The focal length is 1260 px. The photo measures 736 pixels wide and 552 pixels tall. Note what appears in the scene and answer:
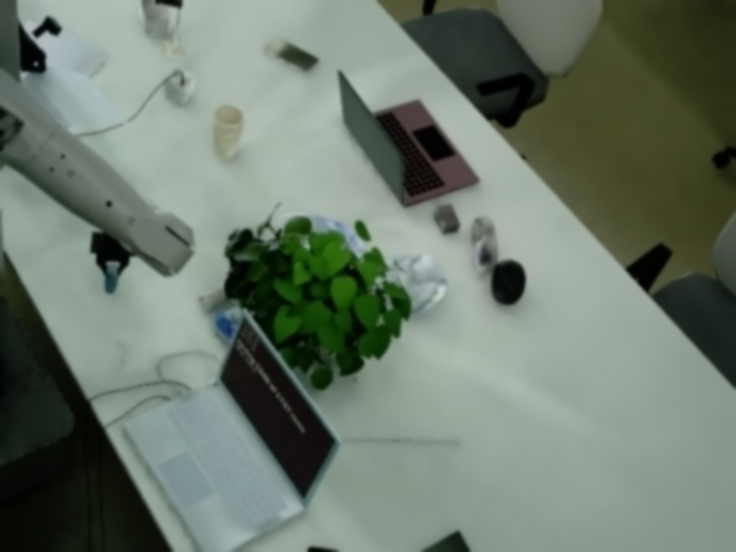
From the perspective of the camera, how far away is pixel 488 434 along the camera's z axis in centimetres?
287.3

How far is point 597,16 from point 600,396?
1.35 m

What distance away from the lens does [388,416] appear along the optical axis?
285.5cm

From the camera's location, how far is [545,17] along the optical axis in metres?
3.98

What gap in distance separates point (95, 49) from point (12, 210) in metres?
0.59

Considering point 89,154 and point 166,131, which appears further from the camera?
point 166,131

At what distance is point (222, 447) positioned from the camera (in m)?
2.70

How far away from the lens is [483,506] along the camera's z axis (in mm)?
2759

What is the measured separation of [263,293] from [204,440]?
34.0 centimetres

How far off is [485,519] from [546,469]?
0.675 ft

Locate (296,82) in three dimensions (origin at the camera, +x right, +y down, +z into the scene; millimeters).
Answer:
(-195, -530, 3443)

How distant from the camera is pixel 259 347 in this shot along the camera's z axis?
2621mm

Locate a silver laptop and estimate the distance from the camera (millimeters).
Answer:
[270, 443], 2689 millimeters

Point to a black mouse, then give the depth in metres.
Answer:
(506, 289), 3.035 metres

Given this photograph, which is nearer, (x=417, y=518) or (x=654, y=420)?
(x=417, y=518)

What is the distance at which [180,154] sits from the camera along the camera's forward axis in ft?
10.54

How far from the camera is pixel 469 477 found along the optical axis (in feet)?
9.17

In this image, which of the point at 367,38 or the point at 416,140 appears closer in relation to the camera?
the point at 416,140

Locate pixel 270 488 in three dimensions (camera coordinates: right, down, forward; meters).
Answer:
(-0.206, 0.450, 2.668)

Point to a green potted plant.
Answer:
(334,293)

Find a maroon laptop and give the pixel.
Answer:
(407,140)
